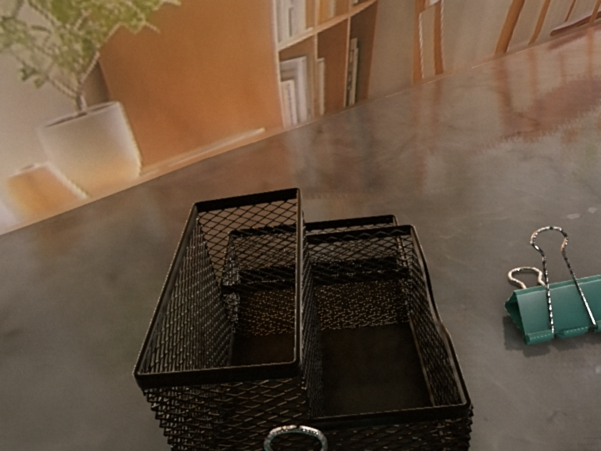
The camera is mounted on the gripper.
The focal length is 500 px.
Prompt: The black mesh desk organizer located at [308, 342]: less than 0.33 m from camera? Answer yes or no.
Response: yes

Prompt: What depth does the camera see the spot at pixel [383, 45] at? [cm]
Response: It's 52.2 cm away.

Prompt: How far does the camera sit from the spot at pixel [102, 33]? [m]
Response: Around 0.393 m.

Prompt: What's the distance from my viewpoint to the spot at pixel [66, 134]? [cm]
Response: The camera is 42.2 cm from the spot at pixel [66, 134].

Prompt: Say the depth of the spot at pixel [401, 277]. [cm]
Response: That's 26.1 cm.

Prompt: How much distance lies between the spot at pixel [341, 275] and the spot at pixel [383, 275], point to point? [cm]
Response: Somewhere around 2.2 cm.

